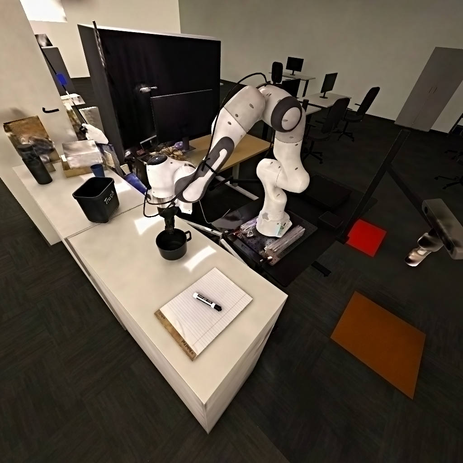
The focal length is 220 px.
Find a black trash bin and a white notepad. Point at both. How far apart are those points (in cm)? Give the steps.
Black trash bin: pixel (94, 204), depth ≈ 99.6 cm
White notepad: pixel (192, 313), depth ≈ 77.8 cm
Offset across the image ≈ 64.6 cm
Depth offset = 99.6 - 77.8 = 21.8 cm
Distance = √(offset across the image² + depth offset²) = √(64.6² + 21.8²) = 68.2 cm
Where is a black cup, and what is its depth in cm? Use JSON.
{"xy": [168, 247], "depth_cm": 98.0}
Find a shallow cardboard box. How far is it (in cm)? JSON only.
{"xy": [85, 170], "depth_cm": 141.0}
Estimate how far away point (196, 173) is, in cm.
67.9
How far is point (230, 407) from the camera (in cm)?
142.1
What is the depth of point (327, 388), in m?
1.530
